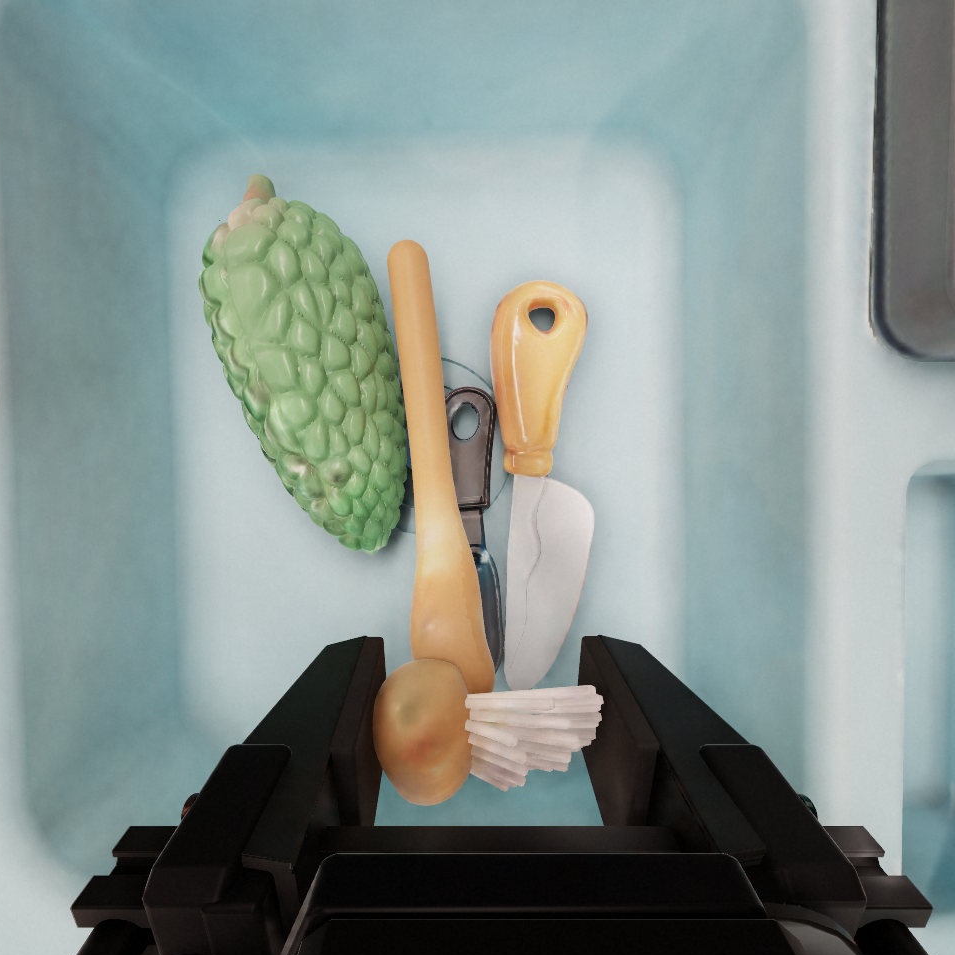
the yellow handled white utensil at column 532, row 644 ahead of fingertips along the gripper's pointing direction - 4.7 cm
the green bitter melon at column 316, row 393 ahead of fingertips along the gripper's pointing direction - 3.1 cm
jaw alignment to the green bitter melon at column 316, row 393 - left 4.0 cm, then up 6.1 cm
the yellow handled white utensil at column 532, row 644 lateral position vs fingertips - right 1.8 cm
